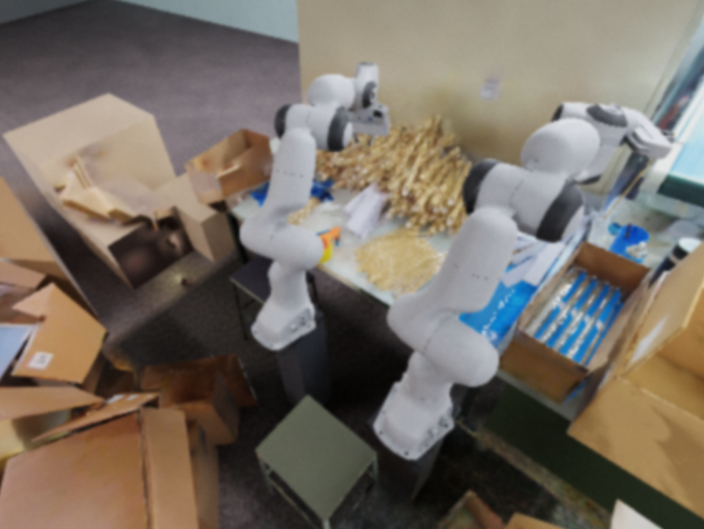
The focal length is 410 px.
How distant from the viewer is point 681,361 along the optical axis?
1142 mm

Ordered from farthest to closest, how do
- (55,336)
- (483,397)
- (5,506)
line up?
(483,397), (55,336), (5,506)

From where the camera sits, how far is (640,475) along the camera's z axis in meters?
0.955

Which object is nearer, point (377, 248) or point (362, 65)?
point (362, 65)

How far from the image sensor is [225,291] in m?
2.262

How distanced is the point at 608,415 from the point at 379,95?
1563 millimetres

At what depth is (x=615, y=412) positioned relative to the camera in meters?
0.894

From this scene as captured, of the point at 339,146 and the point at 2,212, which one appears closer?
the point at 339,146

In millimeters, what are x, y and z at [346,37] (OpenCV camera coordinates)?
(-35, -1041, 1865)

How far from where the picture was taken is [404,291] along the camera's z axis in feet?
4.731

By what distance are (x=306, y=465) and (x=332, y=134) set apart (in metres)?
0.935

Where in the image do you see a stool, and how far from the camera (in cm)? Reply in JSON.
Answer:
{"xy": [309, 463], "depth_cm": 118.0}

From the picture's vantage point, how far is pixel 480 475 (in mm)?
1618

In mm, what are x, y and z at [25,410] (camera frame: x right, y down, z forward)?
(-1010, 452, 1167)

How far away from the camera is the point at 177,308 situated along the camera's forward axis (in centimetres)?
217.9

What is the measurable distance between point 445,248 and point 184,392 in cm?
111.5

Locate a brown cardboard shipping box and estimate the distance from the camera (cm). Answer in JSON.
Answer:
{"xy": [541, 372], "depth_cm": 104.7}

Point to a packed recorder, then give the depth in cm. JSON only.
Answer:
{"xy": [569, 313], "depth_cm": 112.5}

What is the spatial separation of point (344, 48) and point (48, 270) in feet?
5.731

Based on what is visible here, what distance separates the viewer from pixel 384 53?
179.4cm
